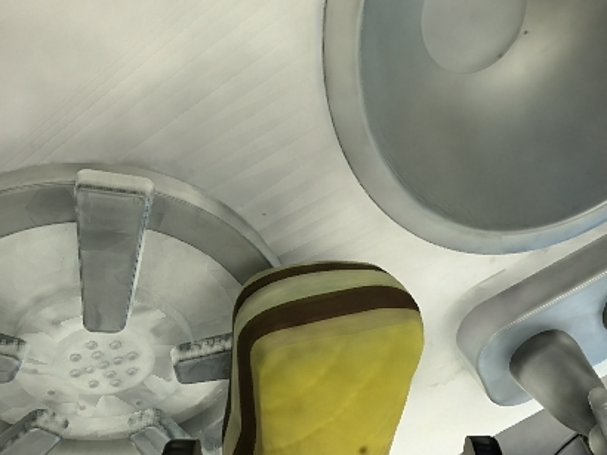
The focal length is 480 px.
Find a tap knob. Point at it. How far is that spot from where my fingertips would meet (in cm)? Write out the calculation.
Where the fingertips would meet: pixel (330, 442), depth ≈ 12.1 cm
Tap knob: pixel (581, 389), depth ≈ 18.0 cm
Ahead = object depth - fingertip depth = 18.0 - 12.1 = 5.9 cm
Right of the fingertips ≈ 9.5 cm
Down from the fingertips ≈ 0.6 cm
Total distance = √(ahead² + right² + down²) = √(5.9² + 9.5² + 0.6²) = 11.2 cm
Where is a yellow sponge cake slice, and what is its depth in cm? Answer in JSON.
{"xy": [308, 417], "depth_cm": 11.3}
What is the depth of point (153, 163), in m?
0.142
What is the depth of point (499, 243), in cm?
18.8
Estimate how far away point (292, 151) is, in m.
0.151
